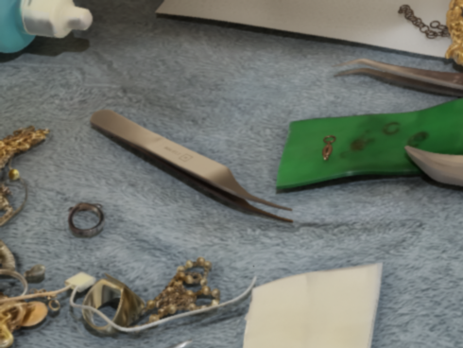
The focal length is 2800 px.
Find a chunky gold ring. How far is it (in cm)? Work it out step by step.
Location: (112, 287)
Edge pixels: (91, 287), (137, 314)
Apparent size = √((137 - 91)² + (314 - 287)²) = 53 px
Real size ≈ 1.9 cm
Distance from the camera = focal length · real size / apparent size = 2800 · 1.9 / 53 = 100.4 cm
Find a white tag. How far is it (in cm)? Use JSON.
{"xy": [79, 279], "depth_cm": 99.9}
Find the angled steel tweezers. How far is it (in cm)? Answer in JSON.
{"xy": [430, 83], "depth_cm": 105.0}
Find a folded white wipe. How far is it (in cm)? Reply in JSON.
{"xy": [335, 313], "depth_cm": 95.3}
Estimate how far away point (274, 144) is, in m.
1.050
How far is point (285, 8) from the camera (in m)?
1.107
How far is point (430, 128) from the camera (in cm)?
102.5
